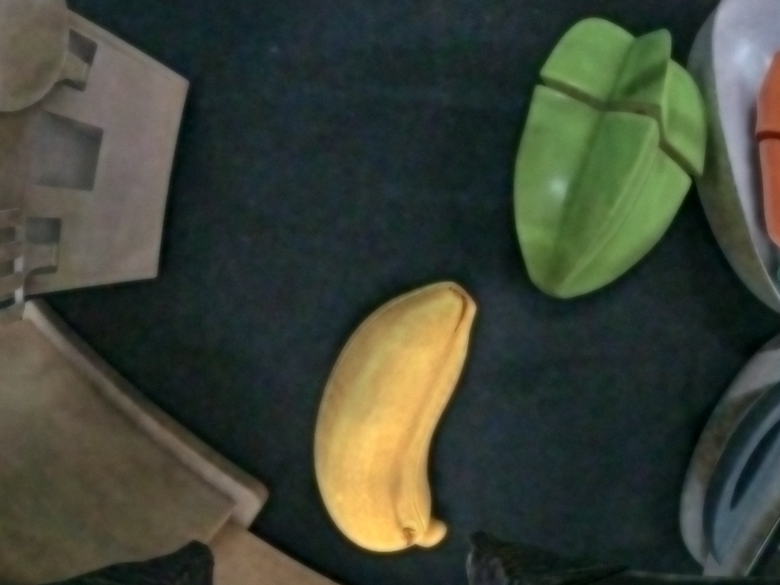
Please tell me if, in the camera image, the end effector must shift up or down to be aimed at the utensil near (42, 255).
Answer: Up.
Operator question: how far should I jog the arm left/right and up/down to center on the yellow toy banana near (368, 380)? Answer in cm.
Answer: 0.7 cm right, 3.1 cm up.
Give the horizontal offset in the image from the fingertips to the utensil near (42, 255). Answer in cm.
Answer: 7.3 cm left.
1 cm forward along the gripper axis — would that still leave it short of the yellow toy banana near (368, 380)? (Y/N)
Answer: Y.
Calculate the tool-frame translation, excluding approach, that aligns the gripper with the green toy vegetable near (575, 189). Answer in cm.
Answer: 5.4 cm right, 7.6 cm up.
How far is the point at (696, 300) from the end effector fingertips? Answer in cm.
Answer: 13.4 cm.
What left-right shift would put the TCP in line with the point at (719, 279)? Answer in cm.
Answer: 13.3 cm right.
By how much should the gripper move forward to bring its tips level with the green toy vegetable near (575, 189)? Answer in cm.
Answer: 1.5 cm.
